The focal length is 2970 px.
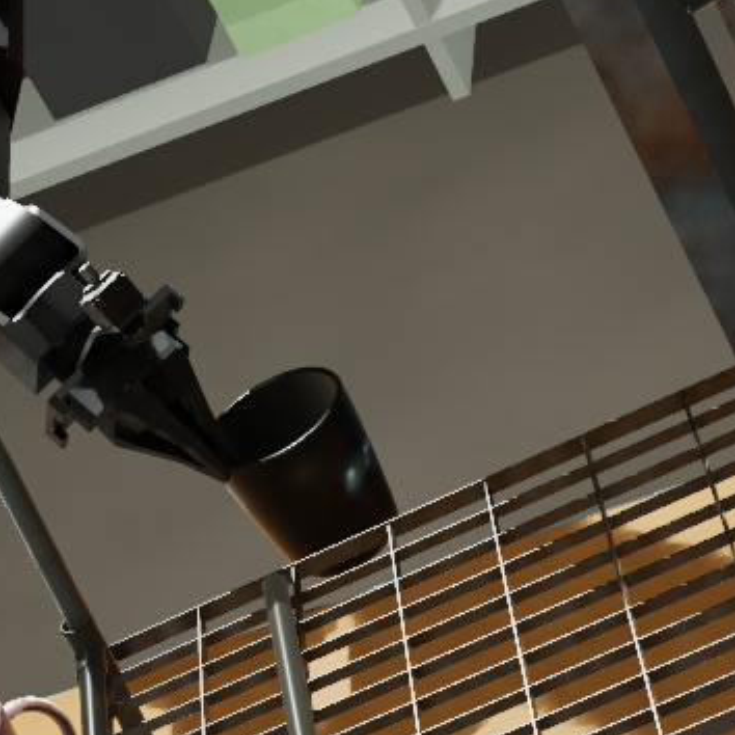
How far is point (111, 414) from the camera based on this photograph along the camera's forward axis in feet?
5.634

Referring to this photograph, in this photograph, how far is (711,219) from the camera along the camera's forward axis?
1962mm

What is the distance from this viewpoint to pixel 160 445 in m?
1.742

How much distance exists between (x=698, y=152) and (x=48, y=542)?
1.814 ft

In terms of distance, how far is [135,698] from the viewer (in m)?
1.620

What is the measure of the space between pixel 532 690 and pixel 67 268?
0.424 m

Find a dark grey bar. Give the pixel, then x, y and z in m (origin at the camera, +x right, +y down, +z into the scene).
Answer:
(302, 723), at (-0.033, 0.180, 1.508)

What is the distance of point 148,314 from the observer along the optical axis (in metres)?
1.721

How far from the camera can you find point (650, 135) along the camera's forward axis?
76.06 inches

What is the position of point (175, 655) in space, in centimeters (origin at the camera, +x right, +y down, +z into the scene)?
(-10.6, 15.8, 164.0)

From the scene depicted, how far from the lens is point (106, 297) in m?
1.643

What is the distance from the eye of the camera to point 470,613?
1541mm

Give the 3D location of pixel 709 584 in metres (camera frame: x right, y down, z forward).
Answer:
(0.169, 0.107, 1.476)

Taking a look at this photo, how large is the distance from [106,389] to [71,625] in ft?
0.472

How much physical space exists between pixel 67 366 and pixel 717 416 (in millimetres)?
386
